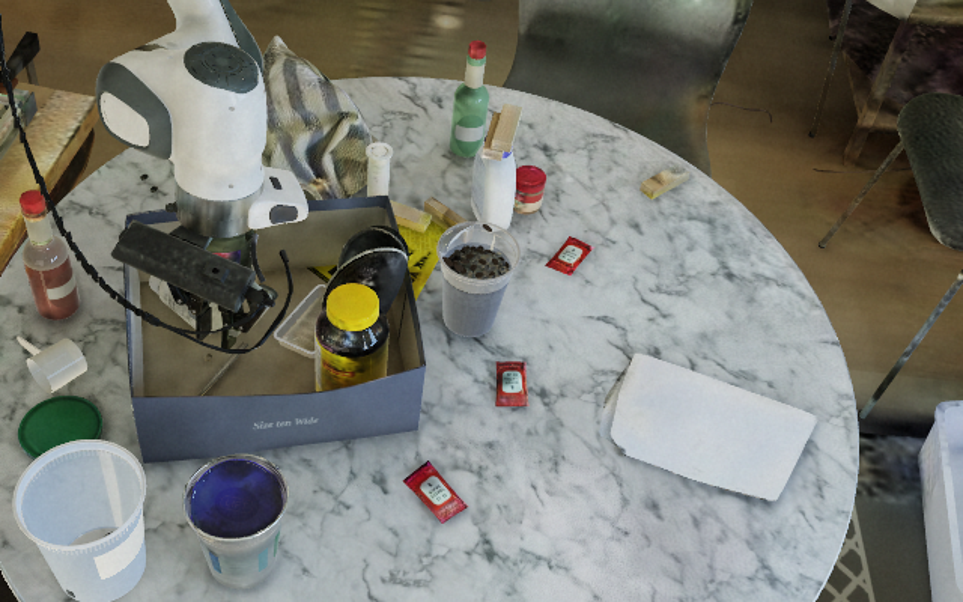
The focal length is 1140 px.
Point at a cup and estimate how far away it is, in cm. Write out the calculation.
Position in the image: (250, 562)
Edge pixels: (198, 540), (288, 497)
Apparent span = sqrt((288 - 198)^2 + (540 - 497)^2) = 100 px
True span: about 9.6 cm
Distance = focal length * true span / apparent span = 1140 * 9.6 / 100 = 109.4 cm
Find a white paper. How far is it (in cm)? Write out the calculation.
Position in the image: (674, 410)
Edge pixels: (606, 394), (795, 462)
Apparent span = sqrt((795 - 606)^2 + (462 - 394)^2) = 201 px
True span: about 22.9 cm
Distance = focal length * true span / apparent span = 1140 * 22.9 / 201 = 129.9 cm
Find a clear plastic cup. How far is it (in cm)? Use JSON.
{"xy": [83, 473], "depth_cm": 110.7}
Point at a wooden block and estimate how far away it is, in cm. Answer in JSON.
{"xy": [652, 184], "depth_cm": 159.3}
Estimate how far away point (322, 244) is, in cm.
141.8
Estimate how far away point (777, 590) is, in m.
1.203
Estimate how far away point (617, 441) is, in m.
1.305
